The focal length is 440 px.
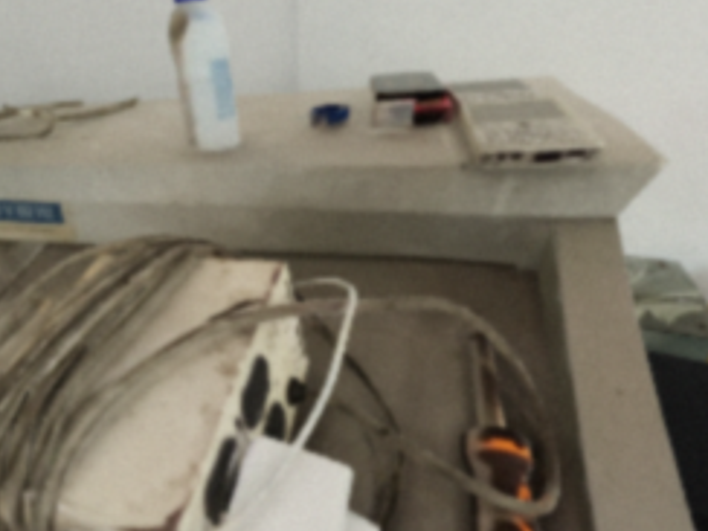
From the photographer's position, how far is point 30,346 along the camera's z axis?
6.93 inches

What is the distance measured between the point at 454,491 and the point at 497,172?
21.4 cm

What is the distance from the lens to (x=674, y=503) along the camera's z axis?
241 millimetres

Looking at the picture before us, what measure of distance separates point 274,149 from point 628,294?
0.272m

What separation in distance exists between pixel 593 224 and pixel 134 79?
0.723 meters

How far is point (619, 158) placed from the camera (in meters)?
0.346

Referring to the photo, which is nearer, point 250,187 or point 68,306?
point 68,306

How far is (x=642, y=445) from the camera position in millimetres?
259

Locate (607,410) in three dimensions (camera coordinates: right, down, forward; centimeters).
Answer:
(12.7, 7.9, 27.1)

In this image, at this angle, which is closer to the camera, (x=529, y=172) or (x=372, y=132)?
(x=529, y=172)

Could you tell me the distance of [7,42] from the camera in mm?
705

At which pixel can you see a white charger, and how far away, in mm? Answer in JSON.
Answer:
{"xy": [265, 517], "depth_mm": 154}

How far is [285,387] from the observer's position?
0.821 ft

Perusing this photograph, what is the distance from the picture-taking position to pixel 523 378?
0.281 meters

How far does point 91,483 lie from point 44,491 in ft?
0.058

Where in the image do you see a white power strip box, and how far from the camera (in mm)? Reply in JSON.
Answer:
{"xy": [161, 436], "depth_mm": 160}

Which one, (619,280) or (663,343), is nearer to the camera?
(619,280)

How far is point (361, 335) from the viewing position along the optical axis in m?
0.332

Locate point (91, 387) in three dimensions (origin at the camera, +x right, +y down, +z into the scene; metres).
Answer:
(-0.121, 0.056, 0.176)
